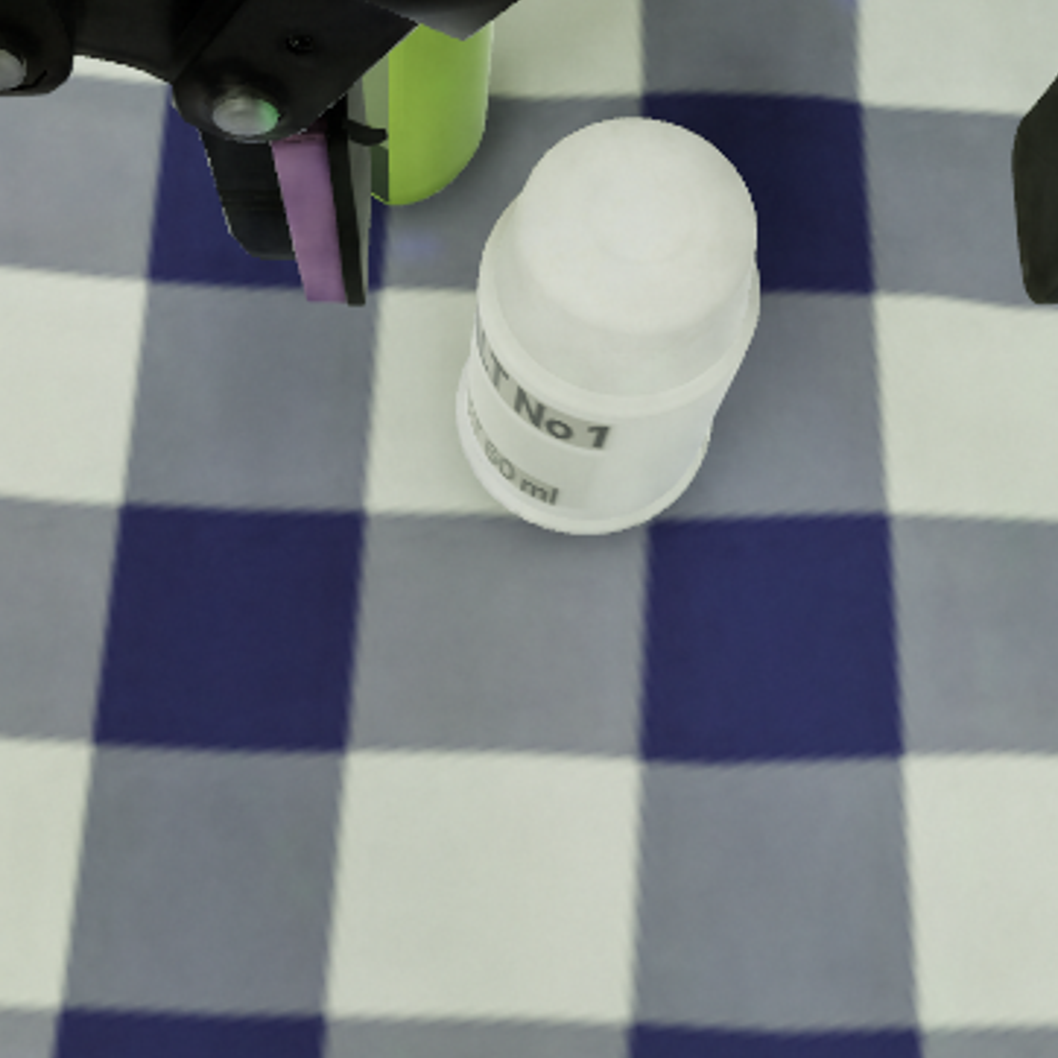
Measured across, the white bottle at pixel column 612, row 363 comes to 38 mm.
